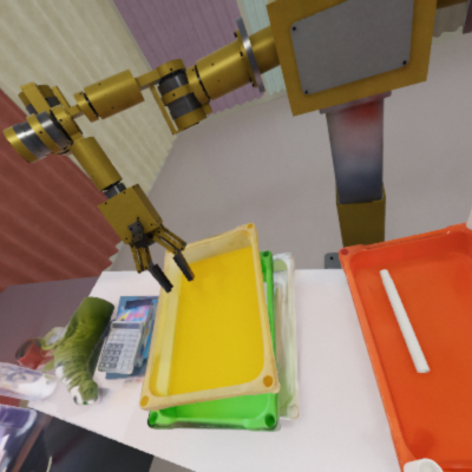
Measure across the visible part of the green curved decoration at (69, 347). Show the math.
Actual size ≈ 18.9 cm
Edges: (41, 342), (92, 352)
Apparent size = √((92 - 41)² + (352 - 342)²) = 52 px
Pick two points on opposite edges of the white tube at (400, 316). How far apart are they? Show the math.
Actual size ≈ 23.2 cm
Edges: (381, 270), (424, 372)
Apparent size = √((424 - 381)² + (372 - 270)²) = 111 px
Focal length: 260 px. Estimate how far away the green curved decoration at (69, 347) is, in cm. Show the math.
Distance = focal length · actual size / apparent size = 260 · 18.9 / 52 = 94.5 cm
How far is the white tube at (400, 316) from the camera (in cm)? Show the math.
Distance = focal length · actual size / apparent size = 260 · 23.2 / 111 = 54.3 cm
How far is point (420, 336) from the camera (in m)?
0.563
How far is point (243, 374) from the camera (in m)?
0.597
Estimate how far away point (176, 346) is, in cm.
70.5
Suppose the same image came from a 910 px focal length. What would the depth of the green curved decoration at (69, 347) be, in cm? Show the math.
Distance = focal length · actual size / apparent size = 910 · 18.9 / 52 = 330.8 cm
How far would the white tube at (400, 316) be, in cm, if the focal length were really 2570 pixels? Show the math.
Distance = focal length · actual size / apparent size = 2570 · 23.2 / 111 = 537.2 cm
